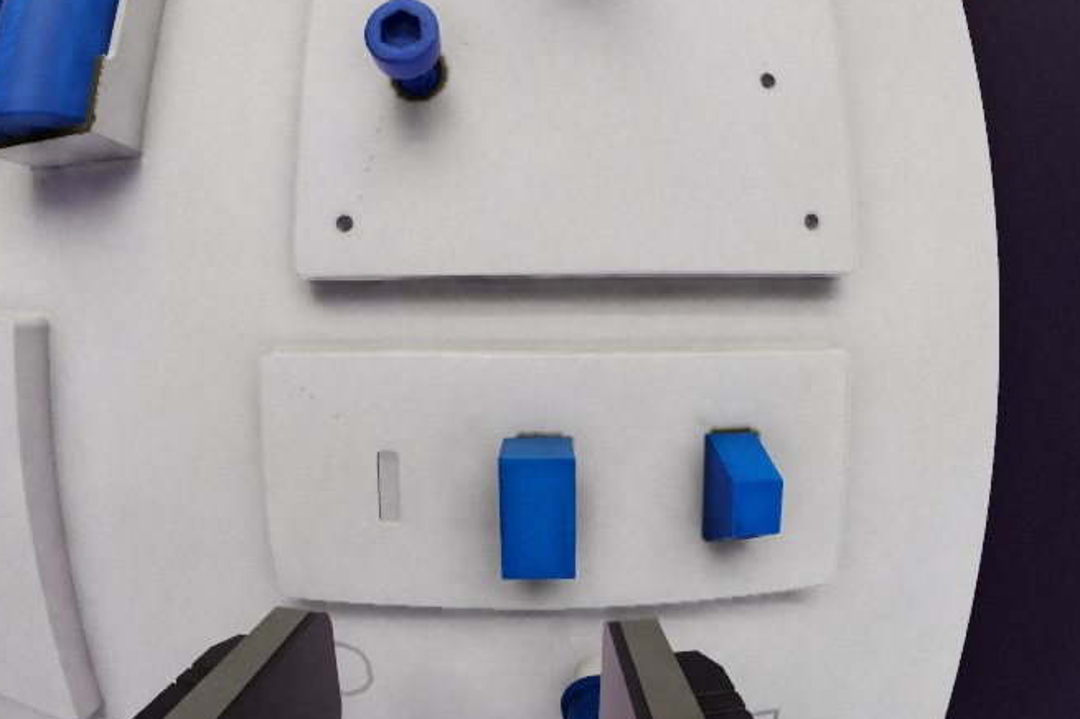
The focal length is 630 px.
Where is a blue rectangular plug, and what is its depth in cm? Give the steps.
Pixel: (546, 503)
Edges: (500, 508), (575, 508)
Span in pixels = 575 - 500 = 75 px
Actual span: about 1.2 cm
Distance from the camera = focal length * actual span / span in pixels = 630 * 1.2 / 75 = 10.1 cm
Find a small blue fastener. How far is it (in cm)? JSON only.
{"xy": [388, 40], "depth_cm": 10.0}
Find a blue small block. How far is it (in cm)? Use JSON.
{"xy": [752, 480], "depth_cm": 9.8}
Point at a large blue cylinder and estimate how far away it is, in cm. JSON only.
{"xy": [55, 66], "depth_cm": 9.5}
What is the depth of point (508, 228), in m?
0.114
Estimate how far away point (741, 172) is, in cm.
11.5
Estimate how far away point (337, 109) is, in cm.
11.5
